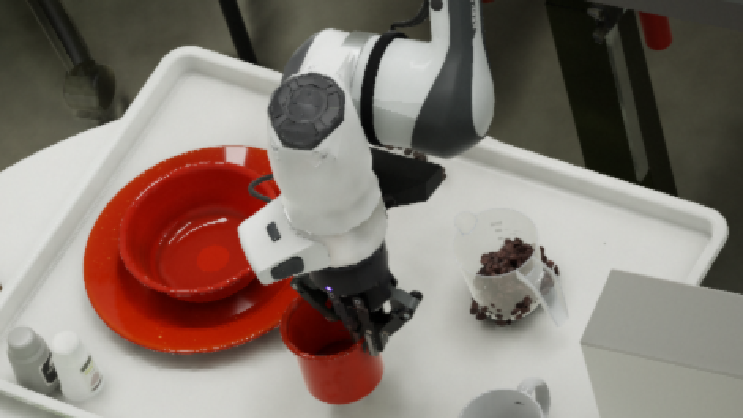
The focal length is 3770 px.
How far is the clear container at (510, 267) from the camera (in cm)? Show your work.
Real size ~ 7.5 cm
Edges: (468, 286), (540, 255)
Apparent size = sqrt((540 - 468)**2 + (286 - 255)**2) = 78 px
Distance from the camera = focal length * real size / apparent size = 3770 * 7.5 / 78 = 362.5 cm
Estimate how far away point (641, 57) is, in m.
4.052
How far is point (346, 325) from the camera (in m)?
3.489
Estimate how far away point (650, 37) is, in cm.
391.8
